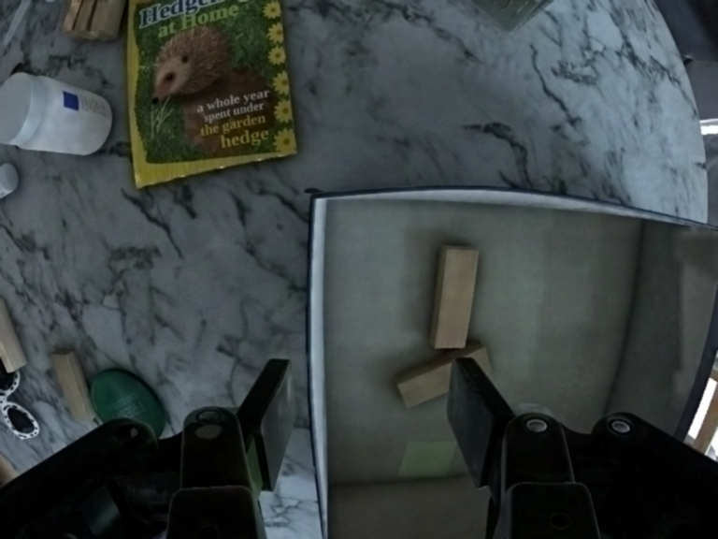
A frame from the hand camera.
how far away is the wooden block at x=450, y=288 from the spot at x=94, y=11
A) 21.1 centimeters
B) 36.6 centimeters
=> B
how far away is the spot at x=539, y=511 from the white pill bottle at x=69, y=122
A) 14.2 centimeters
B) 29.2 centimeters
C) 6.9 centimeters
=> B
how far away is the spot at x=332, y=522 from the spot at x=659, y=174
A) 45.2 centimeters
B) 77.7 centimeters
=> A
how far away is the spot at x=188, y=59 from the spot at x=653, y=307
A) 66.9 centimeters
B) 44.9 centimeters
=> B
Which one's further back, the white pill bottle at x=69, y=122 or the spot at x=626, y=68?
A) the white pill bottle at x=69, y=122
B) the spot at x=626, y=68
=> B
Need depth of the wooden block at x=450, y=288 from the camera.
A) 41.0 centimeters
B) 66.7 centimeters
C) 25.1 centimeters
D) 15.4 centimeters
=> C
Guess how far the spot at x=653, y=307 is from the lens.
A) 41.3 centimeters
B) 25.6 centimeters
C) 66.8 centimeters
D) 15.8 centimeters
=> B
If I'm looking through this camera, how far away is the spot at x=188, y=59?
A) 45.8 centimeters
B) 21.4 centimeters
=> B
